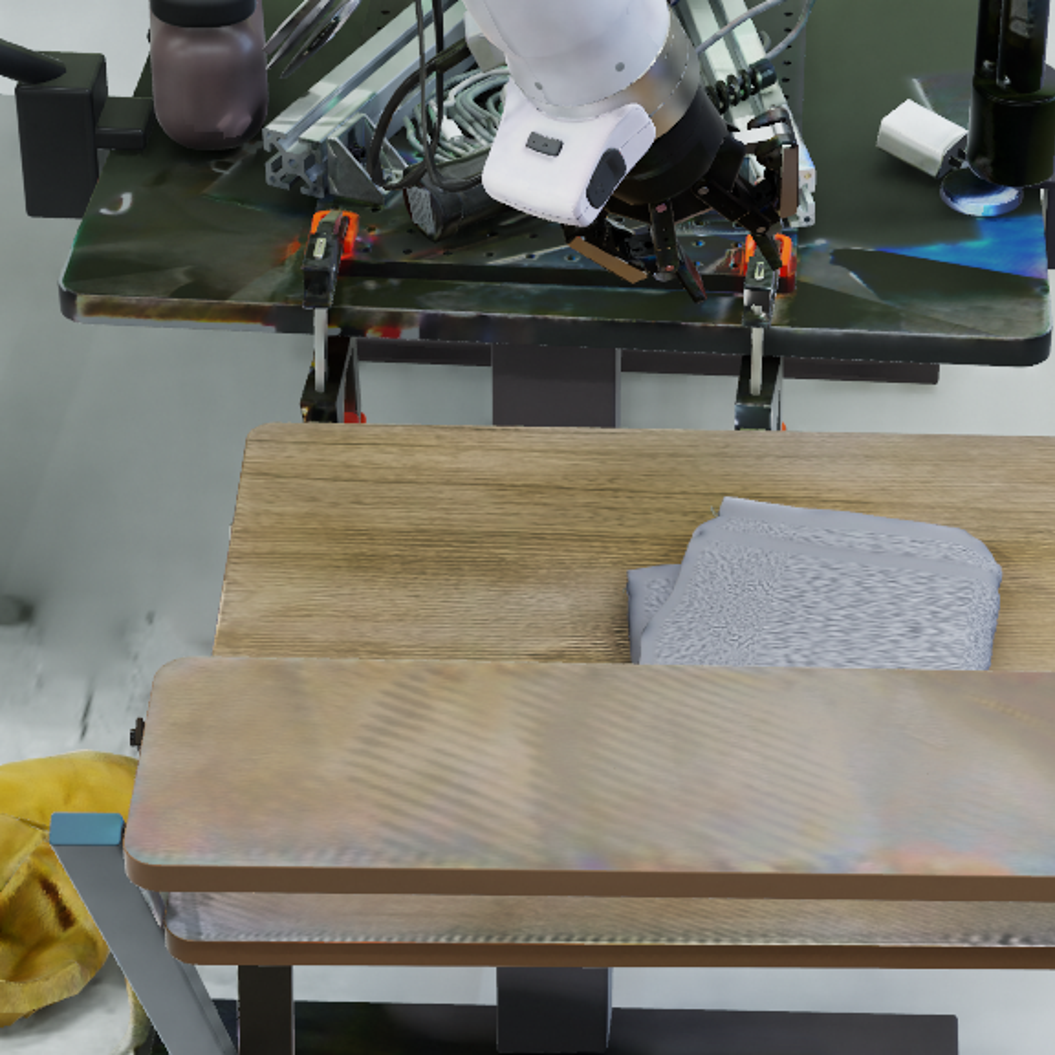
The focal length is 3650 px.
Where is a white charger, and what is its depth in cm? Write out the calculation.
Pixel: (916, 140)
Opposite edges: (884, 119), (959, 159)
Size in pixels = sqrt((959 - 884)^2 + (159 - 119)^2) = 85 px
Real size: about 5.7 cm
Distance = focal length * real size / size in pixels = 3650 * 5.7 / 85 = 244.8 cm
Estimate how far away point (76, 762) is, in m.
2.789
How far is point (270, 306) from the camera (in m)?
2.193
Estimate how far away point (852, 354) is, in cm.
221.3
